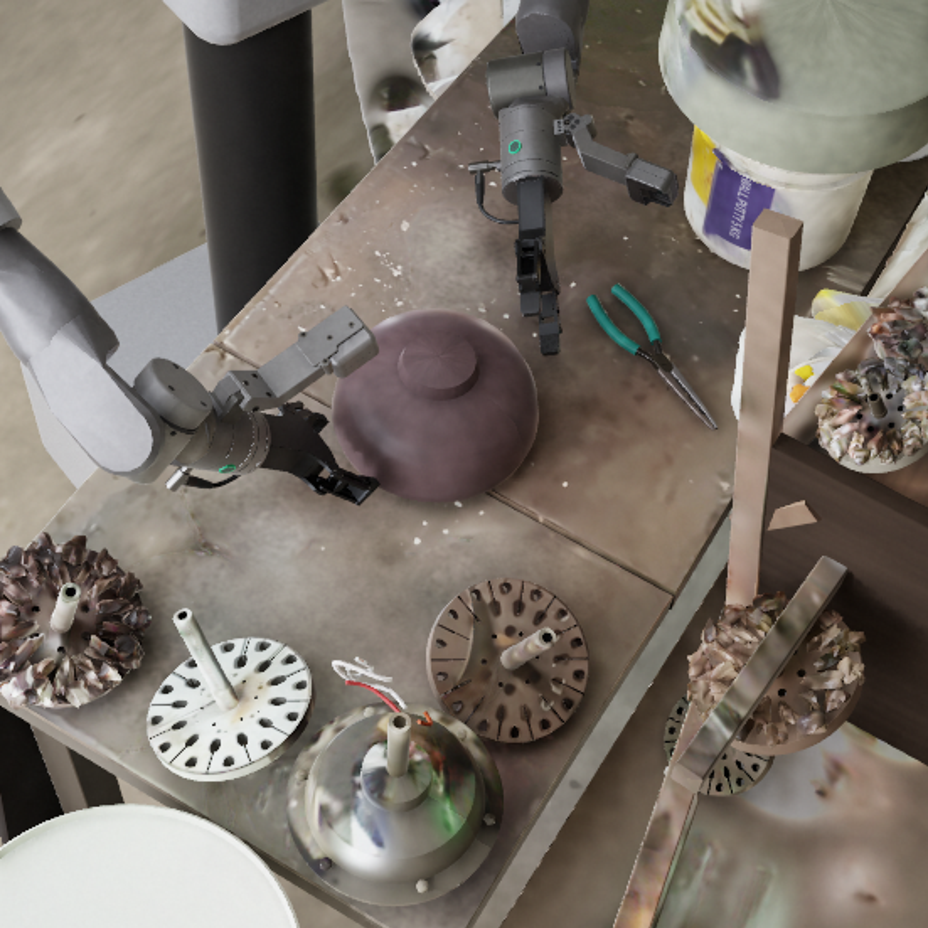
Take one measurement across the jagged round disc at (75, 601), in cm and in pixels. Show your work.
Physical size ~ 14.0 cm
Opposite edges: (75, 535), (75, 705)
Size in the image = 705 - 535 = 170 px
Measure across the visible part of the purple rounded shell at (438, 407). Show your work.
Physical size ~ 18.0 cm
Opposite edges: (382, 488), (494, 327)
Size in the image = sqrt((494 - 382)**2 + (488 - 327)**2) = 196 px
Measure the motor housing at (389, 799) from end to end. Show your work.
Physical size ~ 16.5 cm
Opposite edges: (305, 747), (485, 859)
Size in the image = sqrt((485 - 305)**2 + (859 - 747)**2) = 212 px
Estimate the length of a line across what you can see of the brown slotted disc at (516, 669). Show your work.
Physical size ~ 13.7 cm
Opposite edges: (449, 602), (567, 720)
Size in the image = sqrt((567 - 449)**2 + (720 - 602)**2) = 167 px
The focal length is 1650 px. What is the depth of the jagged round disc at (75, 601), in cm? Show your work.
Distance = focal length * physical size / size in the image = 1650 * 14.0 / 170 = 135.9 cm
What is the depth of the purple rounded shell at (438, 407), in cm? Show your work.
Distance = focal length * physical size / size in the image = 1650 * 18.0 / 196 = 151.5 cm
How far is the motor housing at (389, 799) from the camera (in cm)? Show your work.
Distance = focal length * physical size / size in the image = 1650 * 16.5 / 212 = 128.4 cm
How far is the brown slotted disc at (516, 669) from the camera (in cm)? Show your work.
Distance = focal length * physical size / size in the image = 1650 * 13.7 / 167 = 135.4 cm
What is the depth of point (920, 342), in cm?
130.4
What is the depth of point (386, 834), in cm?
121.7
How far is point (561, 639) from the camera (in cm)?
137.8
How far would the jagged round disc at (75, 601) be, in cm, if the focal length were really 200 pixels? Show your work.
Distance = focal length * physical size / size in the image = 200 * 14.0 / 170 = 16.5 cm
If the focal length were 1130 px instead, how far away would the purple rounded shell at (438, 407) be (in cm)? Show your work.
Distance = focal length * physical size / size in the image = 1130 * 18.0 / 196 = 103.8 cm
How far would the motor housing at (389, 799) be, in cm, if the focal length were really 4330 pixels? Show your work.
Distance = focal length * physical size / size in the image = 4330 * 16.5 / 212 = 337.0 cm
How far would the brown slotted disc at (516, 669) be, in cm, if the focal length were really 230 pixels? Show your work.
Distance = focal length * physical size / size in the image = 230 * 13.7 / 167 = 18.9 cm
